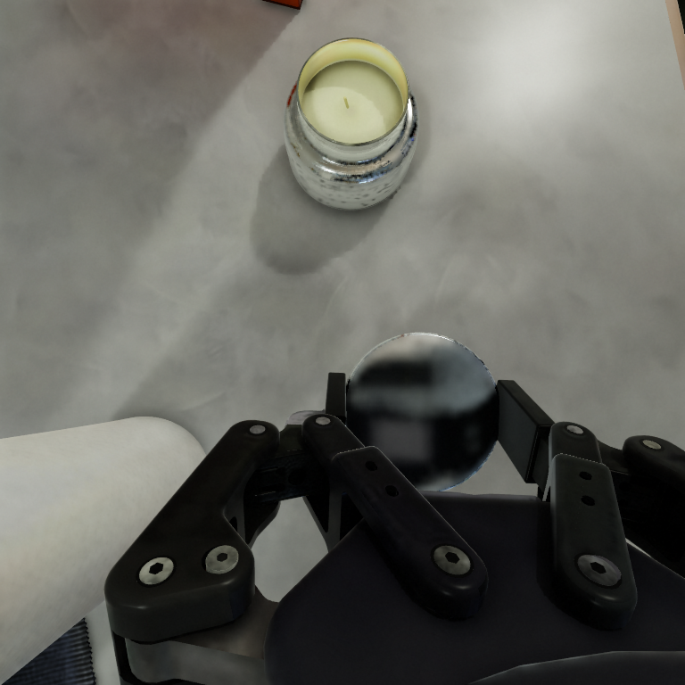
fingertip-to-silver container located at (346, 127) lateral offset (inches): left by 1.2
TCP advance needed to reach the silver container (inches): 3.8
